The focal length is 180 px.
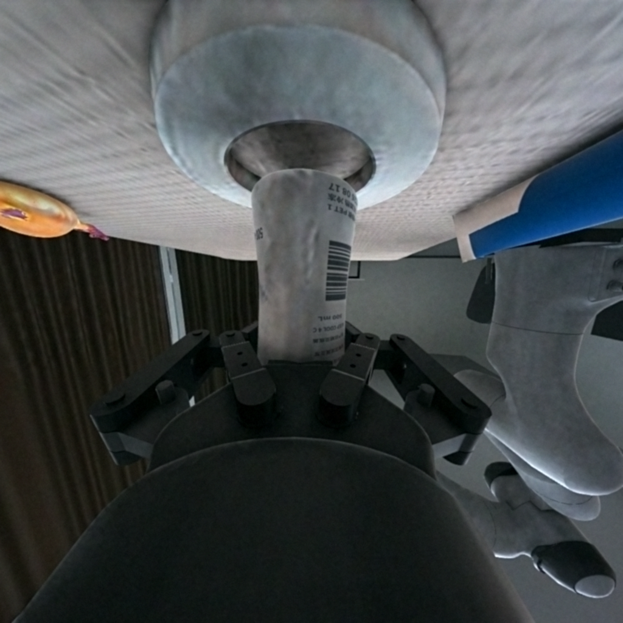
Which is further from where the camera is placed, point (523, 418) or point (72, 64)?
point (523, 418)

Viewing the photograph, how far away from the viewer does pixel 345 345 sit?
0.403 ft

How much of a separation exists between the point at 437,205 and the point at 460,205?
0.02 metres

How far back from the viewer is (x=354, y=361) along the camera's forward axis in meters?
0.08

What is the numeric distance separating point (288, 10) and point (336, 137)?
0.06 m

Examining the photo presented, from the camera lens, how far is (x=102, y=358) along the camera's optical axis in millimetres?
532

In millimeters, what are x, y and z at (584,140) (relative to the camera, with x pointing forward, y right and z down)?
(90, 135, -85)

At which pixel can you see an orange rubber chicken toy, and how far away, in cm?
[20,216], 14.3 cm

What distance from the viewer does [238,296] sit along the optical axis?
0.89m

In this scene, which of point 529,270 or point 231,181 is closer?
point 231,181

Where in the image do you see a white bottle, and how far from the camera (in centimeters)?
(302, 269), 8.6 centimeters

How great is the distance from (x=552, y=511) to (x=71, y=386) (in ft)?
3.95

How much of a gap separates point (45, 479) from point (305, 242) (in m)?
0.84

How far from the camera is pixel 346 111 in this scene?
0.207ft

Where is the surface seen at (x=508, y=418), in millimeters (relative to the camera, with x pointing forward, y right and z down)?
(336, 366, 198)

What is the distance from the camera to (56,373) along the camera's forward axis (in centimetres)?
44.4

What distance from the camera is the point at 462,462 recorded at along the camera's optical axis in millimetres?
67

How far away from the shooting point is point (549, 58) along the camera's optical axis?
0.06m

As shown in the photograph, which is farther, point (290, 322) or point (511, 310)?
point (511, 310)
